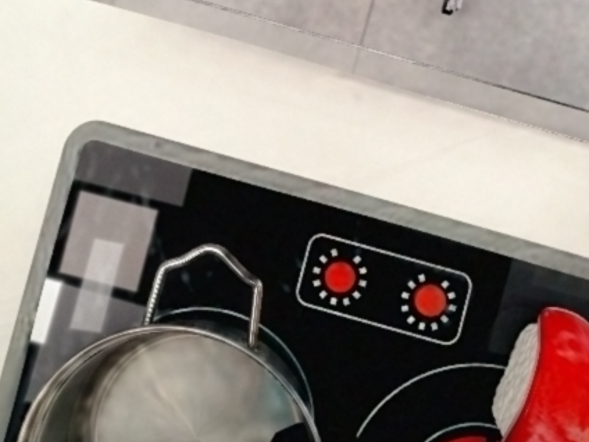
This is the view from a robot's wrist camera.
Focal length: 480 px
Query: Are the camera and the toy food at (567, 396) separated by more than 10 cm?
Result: yes
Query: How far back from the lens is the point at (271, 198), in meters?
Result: 0.193
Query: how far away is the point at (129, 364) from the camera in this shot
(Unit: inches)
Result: 7.3
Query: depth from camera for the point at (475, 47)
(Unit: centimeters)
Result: 85.1
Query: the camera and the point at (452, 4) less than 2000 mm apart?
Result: yes
